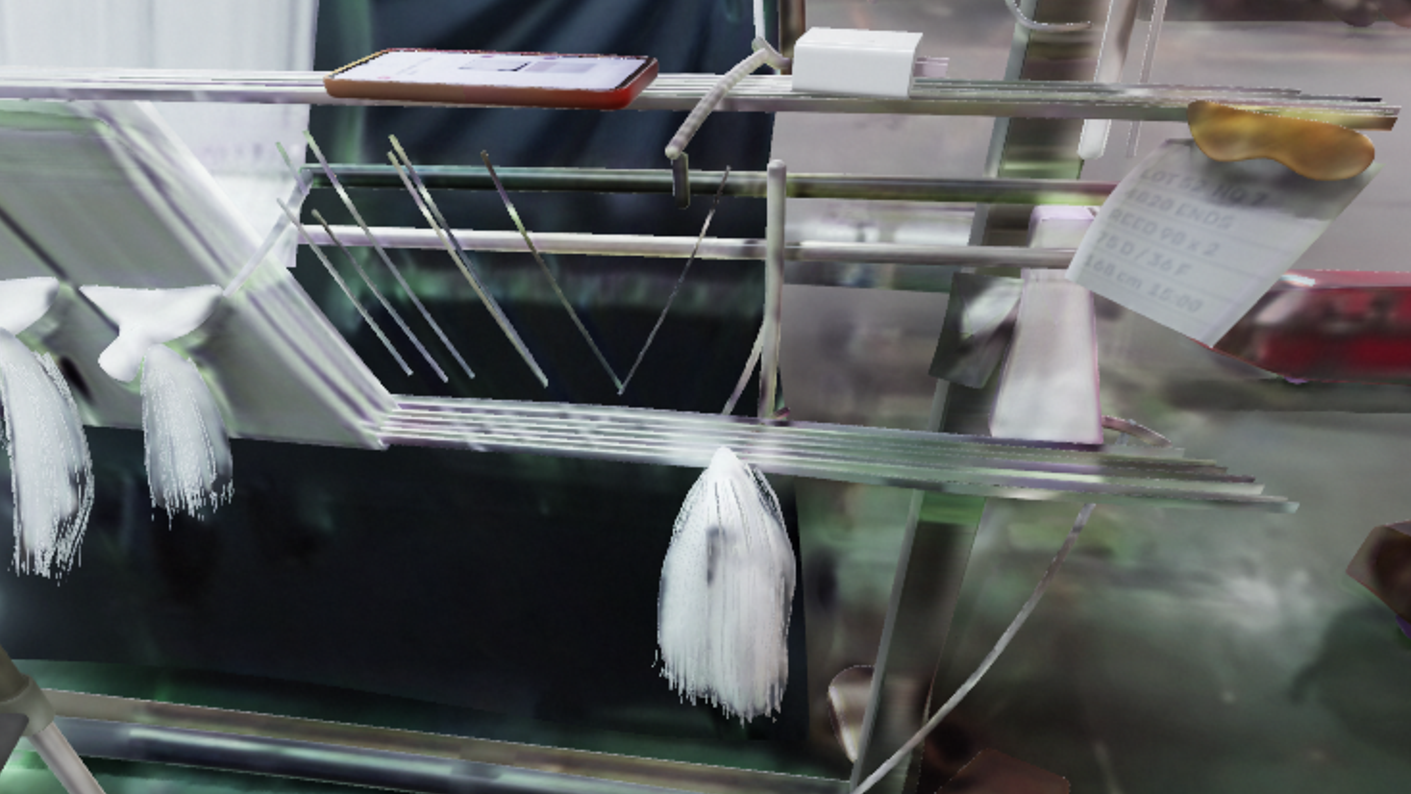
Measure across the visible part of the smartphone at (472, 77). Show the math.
Actual size ≈ 17.3 cm
Edge pixels: (328, 73), (651, 84)
Size in the image = √((651 - 328)² + (84 - 73)²) = 323 px
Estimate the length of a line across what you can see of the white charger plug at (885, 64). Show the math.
Actual size ≈ 7.5 cm
Edge pixels: (794, 59), (947, 69)
Size in the image = √((947 - 794)² + (69 - 59)²) = 153 px
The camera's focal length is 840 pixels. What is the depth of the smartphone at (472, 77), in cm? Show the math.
Depth = focal length · actual size / size in the image = 840 · 17.3 / 323 = 45.0 cm
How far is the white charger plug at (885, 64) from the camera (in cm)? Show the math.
Depth = focal length · actual size / size in the image = 840 · 7.5 / 153 = 41.2 cm
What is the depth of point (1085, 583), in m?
1.486
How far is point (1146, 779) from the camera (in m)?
1.176
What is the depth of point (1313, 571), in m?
1.500
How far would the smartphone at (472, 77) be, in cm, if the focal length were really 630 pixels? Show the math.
Depth = focal length · actual size / size in the image = 630 · 17.3 / 323 = 33.7 cm
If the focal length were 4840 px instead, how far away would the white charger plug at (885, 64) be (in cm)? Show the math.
Depth = focal length · actual size / size in the image = 4840 · 7.5 / 153 = 237.3 cm
